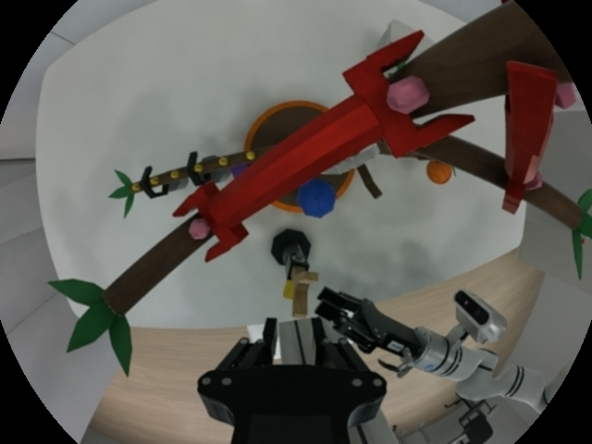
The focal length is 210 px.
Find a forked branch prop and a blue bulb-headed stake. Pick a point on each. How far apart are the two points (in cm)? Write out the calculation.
Forked branch prop: pixel (302, 287), depth ≈ 18.6 cm
Blue bulb-headed stake: pixel (314, 204), depth ≈ 17.9 cm
Difference across the image ≈ 7.3 cm
Depth difference = 18.6 − 17.9 = 0.7 cm
Total distance = √(difference across the image² + depth difference²) = √(7.3² + 0.7²) = 7.3 cm
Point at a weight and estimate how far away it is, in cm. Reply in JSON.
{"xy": [181, 185], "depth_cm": 19.4}
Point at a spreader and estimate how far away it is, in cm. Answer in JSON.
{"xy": [517, 144], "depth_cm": 2.3}
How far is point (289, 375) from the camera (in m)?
0.08
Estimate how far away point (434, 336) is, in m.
0.21
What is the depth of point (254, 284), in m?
0.30
